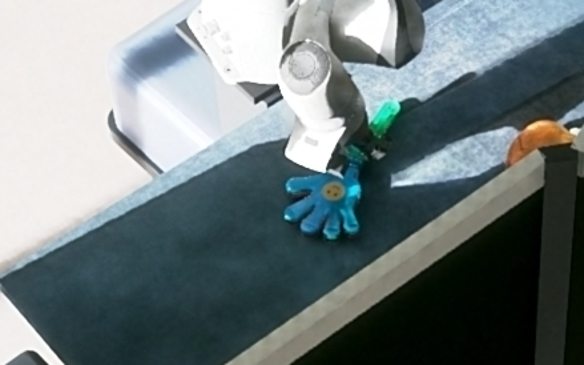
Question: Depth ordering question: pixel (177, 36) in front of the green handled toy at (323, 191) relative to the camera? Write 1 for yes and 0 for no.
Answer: 0

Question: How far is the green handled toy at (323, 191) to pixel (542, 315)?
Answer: 1.18 m

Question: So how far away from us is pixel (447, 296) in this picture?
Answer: 1.55 m

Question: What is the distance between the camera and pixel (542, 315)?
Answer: 1.67 m

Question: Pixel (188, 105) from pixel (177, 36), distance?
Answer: 0.17 m

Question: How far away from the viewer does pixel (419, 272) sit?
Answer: 1.50 m

